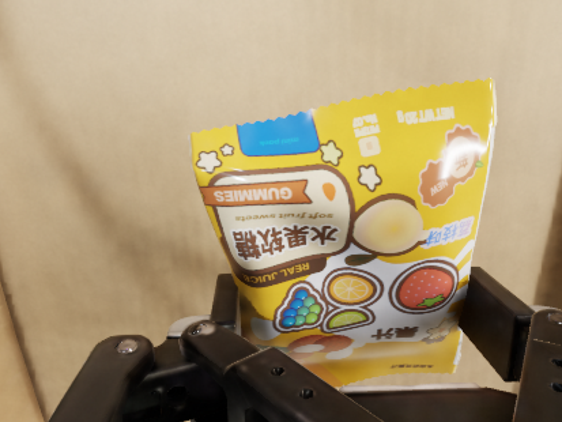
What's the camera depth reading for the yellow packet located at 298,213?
4.9 inches.
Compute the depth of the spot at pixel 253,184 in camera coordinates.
4.8 inches.
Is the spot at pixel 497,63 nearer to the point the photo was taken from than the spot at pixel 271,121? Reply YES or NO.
NO.
